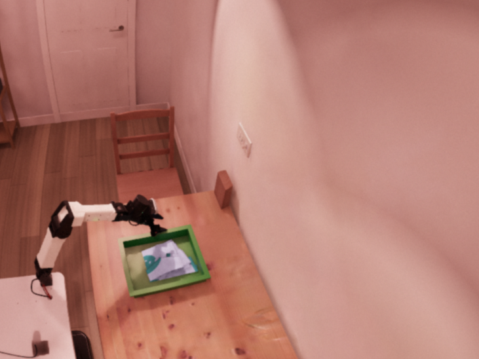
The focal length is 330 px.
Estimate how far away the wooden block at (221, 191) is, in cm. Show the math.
Physical span ≈ 18.6 cm
Edges: (219, 206), (226, 172)
Span in the image = √((226 - 219)² + (206 - 172)²) = 35 px
Depth = focal length × physical span / span in the image = 330 × 18.6 / 35 = 175.4 cm
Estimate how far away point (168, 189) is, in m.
2.09
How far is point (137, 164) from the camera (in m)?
2.78
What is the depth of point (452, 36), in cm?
48.5
